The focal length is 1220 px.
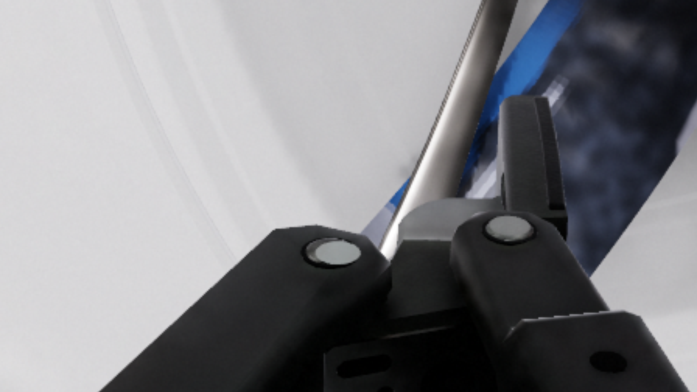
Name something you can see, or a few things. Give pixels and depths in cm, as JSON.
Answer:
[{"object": "steel fork", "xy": [456, 125], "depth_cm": 21.9}]

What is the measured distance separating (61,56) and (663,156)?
0.419 feet

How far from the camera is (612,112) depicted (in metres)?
0.236

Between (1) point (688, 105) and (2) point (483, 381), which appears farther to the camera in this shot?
(1) point (688, 105)

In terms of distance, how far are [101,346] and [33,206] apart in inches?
1.58

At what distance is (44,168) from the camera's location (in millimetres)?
281

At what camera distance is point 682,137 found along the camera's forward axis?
23.7 cm

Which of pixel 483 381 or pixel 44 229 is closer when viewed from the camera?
pixel 483 381

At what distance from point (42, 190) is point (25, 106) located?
21 millimetres

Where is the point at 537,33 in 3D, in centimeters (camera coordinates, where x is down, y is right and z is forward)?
(-3.2, 3.7, 23.8)

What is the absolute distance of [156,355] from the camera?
106 mm

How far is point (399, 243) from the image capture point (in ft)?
0.444

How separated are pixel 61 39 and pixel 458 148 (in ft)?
0.309

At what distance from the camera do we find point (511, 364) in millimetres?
106

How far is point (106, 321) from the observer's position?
0.299 m

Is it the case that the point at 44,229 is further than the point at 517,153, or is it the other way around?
the point at 44,229

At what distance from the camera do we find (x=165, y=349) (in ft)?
0.351

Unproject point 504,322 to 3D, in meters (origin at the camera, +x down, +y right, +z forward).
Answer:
(0.012, 0.014, 0.110)
